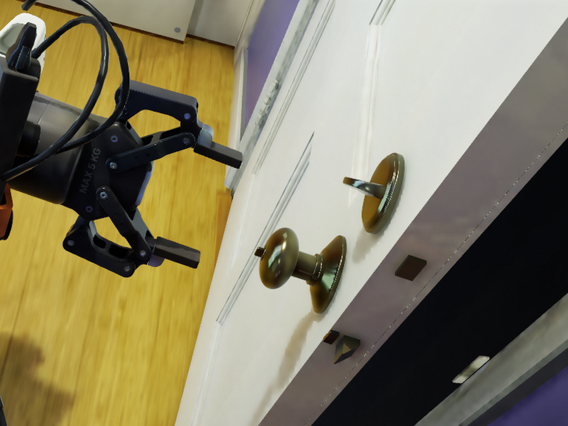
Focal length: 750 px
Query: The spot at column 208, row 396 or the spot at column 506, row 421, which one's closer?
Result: The spot at column 506, row 421 sits closer.
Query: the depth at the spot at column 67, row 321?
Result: I'd estimate 1.5 meters.
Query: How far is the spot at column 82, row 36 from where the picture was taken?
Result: Its depth is about 2.0 meters.
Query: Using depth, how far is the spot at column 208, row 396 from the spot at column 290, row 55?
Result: 0.7 meters or so.
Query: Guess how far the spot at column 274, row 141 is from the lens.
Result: Around 1.5 meters.
